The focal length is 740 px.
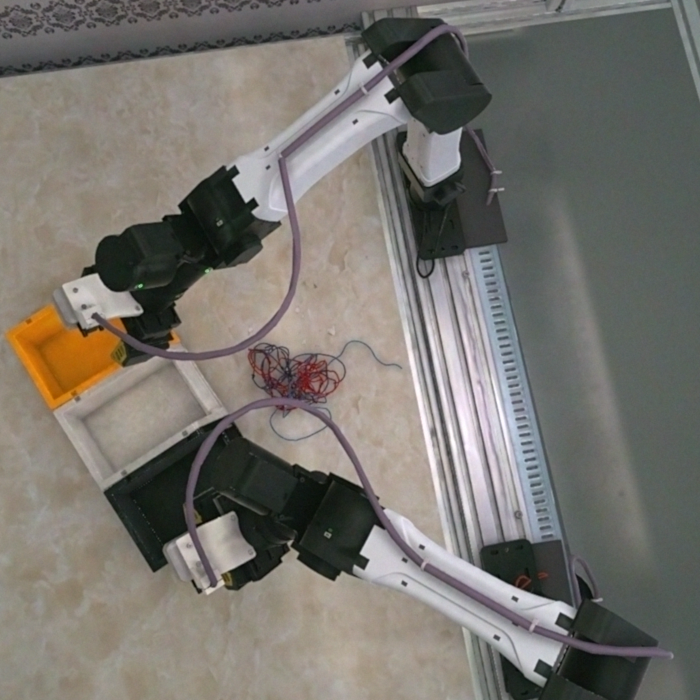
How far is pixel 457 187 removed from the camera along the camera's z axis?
97.1cm

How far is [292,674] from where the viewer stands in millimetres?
976

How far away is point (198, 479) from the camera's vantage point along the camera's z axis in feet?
3.309

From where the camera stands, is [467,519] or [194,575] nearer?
[194,575]

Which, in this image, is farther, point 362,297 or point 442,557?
point 362,297

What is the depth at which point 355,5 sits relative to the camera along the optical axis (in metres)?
1.132

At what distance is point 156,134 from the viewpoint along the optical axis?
1093 mm

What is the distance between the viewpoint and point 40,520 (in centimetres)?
99.0

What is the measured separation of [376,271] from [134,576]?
0.534 meters

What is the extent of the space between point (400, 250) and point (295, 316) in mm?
190

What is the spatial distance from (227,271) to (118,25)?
15.79 inches

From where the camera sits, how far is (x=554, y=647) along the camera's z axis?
1.868ft

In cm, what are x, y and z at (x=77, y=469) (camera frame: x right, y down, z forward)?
(-36.9, 16.2, 100.4)

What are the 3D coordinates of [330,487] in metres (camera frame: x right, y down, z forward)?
(-0.018, 0.127, 0.688)

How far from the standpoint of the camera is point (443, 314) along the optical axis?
3.521ft

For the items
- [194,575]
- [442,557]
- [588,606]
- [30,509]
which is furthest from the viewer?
[30,509]

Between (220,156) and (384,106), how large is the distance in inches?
19.64

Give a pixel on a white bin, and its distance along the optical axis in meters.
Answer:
[129,431], 1.014 meters
